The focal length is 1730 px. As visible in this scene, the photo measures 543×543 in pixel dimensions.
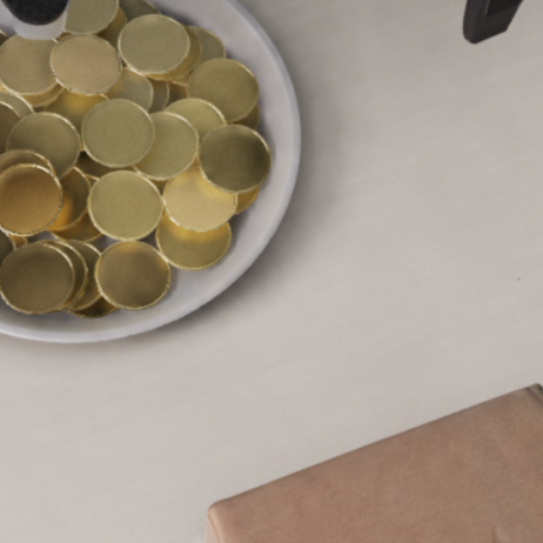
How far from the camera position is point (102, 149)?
78.2cm

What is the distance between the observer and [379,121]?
0.806m

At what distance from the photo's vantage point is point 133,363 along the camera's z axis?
2.477 feet

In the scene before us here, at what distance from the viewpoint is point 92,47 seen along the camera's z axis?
804mm

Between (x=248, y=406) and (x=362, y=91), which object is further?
(x=362, y=91)

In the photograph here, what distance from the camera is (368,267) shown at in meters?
0.777

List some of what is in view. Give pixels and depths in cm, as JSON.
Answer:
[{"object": "gold coin", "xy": [138, 200], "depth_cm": 77.5}]

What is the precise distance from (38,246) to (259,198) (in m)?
0.102

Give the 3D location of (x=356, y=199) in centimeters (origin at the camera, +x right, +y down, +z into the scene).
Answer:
(3.9, -3.3, 79.0)

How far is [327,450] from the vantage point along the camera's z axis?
0.742 m

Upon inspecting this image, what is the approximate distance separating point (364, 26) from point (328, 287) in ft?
0.448

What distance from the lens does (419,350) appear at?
2.500 feet

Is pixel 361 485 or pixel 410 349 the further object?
pixel 410 349

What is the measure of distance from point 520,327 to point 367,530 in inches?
7.03

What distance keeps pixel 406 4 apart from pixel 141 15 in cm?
12.7

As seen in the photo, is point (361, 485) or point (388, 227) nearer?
point (361, 485)

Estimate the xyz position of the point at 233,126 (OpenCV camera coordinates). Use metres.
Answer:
(-0.017, -0.066, 0.789)

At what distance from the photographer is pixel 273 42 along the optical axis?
2.692 ft
